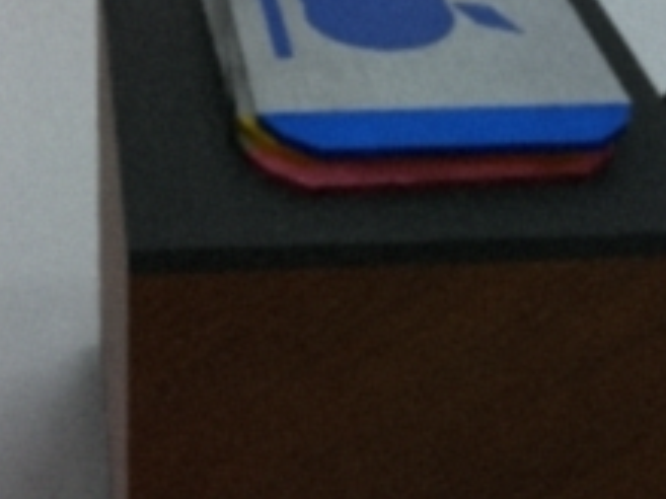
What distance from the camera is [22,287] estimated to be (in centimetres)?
50.7

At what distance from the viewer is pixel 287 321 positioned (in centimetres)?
31.6

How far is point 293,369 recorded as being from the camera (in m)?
0.32

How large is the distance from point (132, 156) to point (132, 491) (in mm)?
70

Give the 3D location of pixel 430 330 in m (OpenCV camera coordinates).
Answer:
(0.019, 0.016, 0.323)

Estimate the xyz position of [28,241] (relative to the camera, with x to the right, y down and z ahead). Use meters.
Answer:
(-0.100, -0.002, 0.526)

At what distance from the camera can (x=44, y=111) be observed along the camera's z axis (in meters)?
0.59

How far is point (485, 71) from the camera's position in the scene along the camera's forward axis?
1.134ft

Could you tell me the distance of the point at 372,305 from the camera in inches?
12.49

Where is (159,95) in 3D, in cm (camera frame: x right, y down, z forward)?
(-3.7, -3.3, 34.6)

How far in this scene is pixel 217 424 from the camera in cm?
32.9

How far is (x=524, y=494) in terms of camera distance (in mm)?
355

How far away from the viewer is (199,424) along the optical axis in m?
0.33
